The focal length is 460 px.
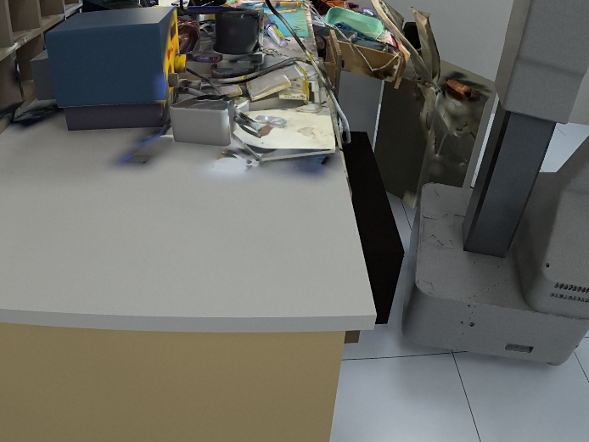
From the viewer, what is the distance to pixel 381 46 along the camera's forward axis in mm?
1230

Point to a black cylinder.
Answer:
(232,40)

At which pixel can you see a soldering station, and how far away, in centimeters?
(117,79), 51.2 centimeters

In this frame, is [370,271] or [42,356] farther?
[370,271]

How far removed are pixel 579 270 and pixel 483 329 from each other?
0.920ft

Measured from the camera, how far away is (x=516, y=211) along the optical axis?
1026mm

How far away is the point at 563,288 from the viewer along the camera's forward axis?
35.91 inches

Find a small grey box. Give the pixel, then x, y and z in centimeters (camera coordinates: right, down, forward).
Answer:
(206,129), at (-10.3, -10.5, 51.5)

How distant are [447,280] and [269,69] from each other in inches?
27.04

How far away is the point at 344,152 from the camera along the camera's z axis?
146.6 centimetres

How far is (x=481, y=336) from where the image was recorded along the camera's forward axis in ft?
3.451

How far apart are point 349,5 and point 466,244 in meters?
0.895

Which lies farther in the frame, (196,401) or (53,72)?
(53,72)

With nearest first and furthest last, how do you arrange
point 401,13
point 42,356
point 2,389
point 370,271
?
point 42,356 < point 2,389 < point 370,271 < point 401,13

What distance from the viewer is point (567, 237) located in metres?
0.931

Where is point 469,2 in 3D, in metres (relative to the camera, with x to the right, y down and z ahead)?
(0.888, -1.166, 2.085)

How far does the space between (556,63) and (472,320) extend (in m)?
0.627

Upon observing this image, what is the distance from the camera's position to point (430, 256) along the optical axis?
44.02 inches

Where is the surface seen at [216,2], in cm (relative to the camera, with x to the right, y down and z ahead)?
(-15.0, -39.1, 75.7)

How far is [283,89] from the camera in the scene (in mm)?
614
